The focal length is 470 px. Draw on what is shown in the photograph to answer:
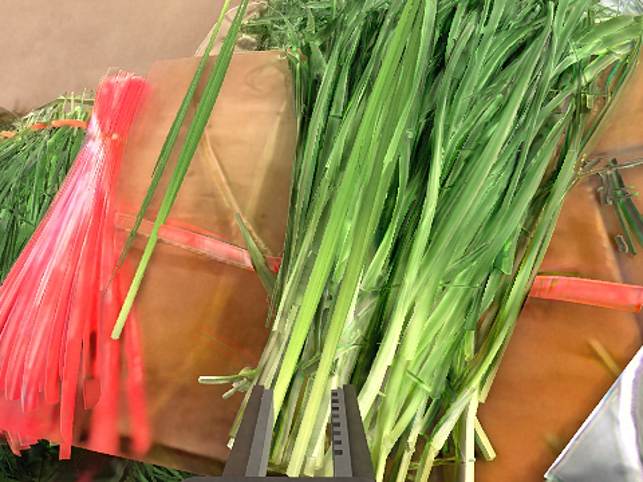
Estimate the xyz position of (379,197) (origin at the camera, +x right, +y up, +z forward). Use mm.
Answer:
(33, 25, 269)

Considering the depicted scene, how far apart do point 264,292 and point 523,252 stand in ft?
0.575

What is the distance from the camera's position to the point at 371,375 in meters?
0.235

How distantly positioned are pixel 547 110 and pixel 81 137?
59.5cm

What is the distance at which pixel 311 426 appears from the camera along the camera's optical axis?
0.207 m

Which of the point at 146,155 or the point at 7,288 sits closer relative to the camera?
the point at 7,288

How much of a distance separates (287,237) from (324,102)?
115mm

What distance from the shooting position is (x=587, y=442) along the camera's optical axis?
0.241 metres

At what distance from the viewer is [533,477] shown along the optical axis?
247 mm

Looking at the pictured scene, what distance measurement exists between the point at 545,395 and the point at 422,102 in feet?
0.661

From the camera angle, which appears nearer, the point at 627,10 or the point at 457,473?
the point at 457,473

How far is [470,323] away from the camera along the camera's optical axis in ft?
0.864

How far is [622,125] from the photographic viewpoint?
12.83 inches

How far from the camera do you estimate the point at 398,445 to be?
26.2cm

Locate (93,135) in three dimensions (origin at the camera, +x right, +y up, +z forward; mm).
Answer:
(-218, 100, 449)

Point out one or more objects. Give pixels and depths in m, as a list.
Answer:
- long thin green leaf (166,149): 0.440 m
- red plastic ties (38,354): 0.360 m

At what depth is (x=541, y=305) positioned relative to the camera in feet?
0.936

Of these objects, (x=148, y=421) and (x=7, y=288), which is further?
(x=7, y=288)
